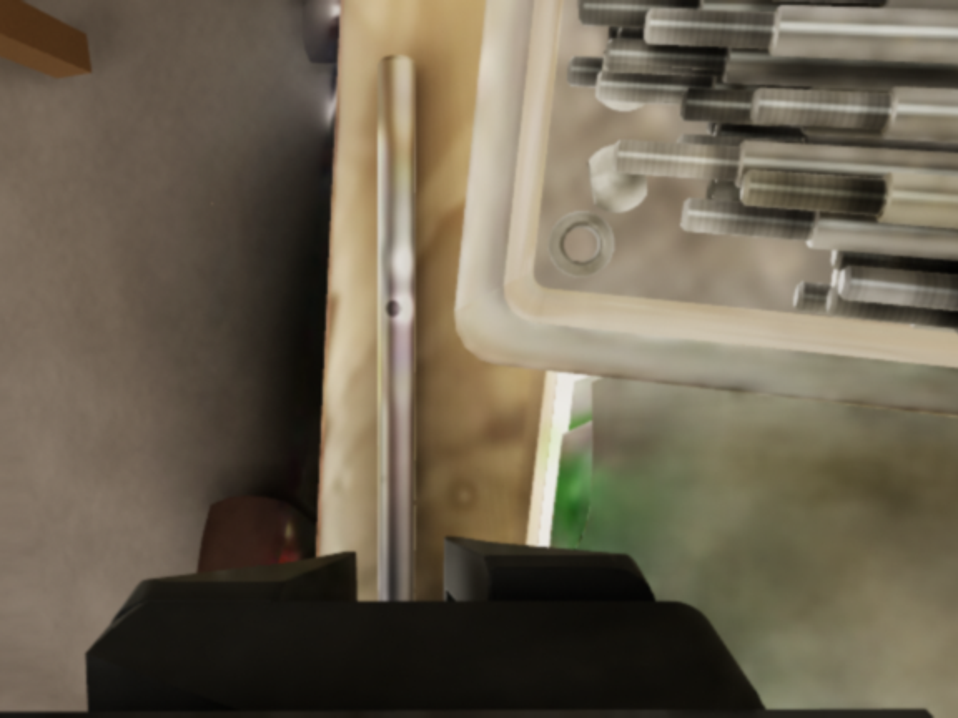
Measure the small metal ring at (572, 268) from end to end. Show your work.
Real size ≈ 1.3 cm
Endpoints: (581, 211), (581, 277)
Apparent size = 277 - 211 = 66 px
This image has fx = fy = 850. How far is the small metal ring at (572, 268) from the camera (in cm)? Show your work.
Distance from the camera = focal length × real size / apparent size = 850 × 1.3 / 66 = 16.7 cm
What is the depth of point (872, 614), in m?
0.138
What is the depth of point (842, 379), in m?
0.097
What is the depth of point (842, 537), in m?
0.137
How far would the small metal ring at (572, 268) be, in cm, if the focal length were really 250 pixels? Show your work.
Distance from the camera = focal length × real size / apparent size = 250 × 1.3 / 66 = 4.9 cm
